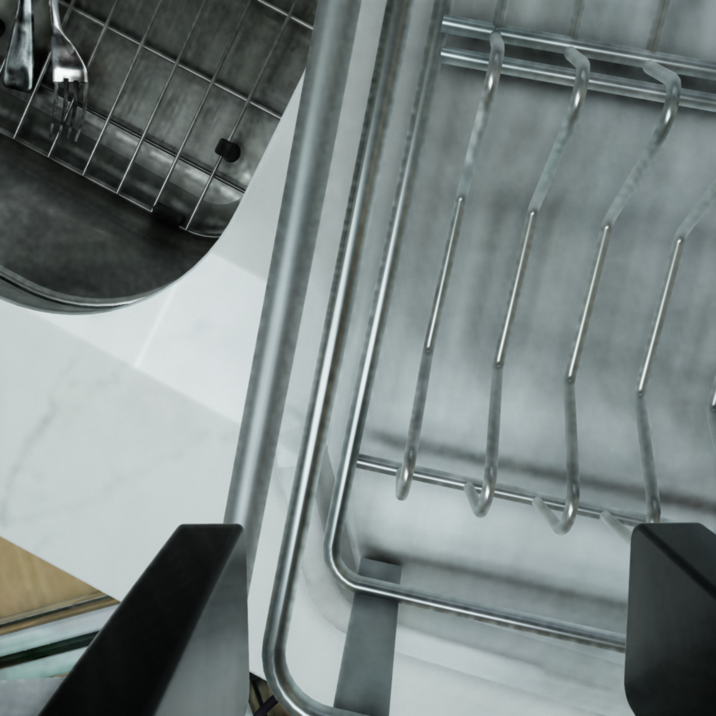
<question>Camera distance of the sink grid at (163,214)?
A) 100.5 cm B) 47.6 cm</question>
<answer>B) 47.6 cm</answer>
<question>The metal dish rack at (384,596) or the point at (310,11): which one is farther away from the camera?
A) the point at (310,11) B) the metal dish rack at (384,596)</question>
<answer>A) the point at (310,11)</answer>
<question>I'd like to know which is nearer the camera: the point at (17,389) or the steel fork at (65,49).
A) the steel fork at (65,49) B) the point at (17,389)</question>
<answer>B) the point at (17,389)</answer>
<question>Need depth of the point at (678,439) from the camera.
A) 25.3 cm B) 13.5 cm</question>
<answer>A) 25.3 cm</answer>
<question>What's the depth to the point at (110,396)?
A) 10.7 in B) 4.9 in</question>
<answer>A) 10.7 in</answer>
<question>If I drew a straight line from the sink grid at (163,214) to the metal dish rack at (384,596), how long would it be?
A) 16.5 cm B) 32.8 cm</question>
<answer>B) 32.8 cm</answer>
